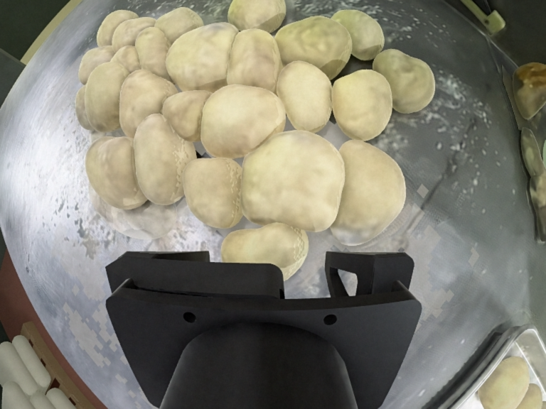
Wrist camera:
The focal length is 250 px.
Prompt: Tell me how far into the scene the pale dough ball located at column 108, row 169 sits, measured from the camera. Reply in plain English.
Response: Approximately 6.6 inches.

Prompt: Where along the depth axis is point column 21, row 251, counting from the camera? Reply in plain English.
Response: Approximately 9.2 inches.

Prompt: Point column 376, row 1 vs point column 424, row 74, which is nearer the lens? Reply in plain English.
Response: That would be point column 424, row 74.

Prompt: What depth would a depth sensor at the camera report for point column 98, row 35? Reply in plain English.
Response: About 8.5 inches.

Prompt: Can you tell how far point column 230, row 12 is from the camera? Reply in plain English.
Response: Its depth is about 8.2 inches.

